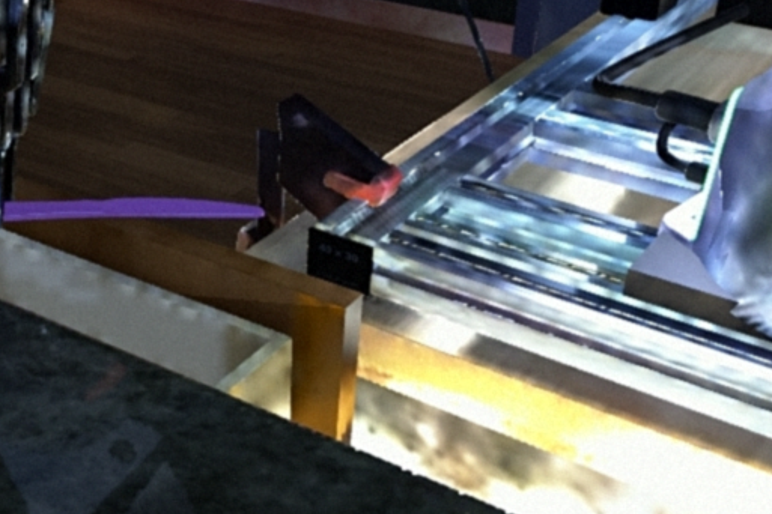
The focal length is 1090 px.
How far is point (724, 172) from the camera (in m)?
0.505
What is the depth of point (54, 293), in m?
0.607
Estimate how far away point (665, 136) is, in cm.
62.8
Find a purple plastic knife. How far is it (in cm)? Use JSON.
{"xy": [110, 209], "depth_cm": 48.7}
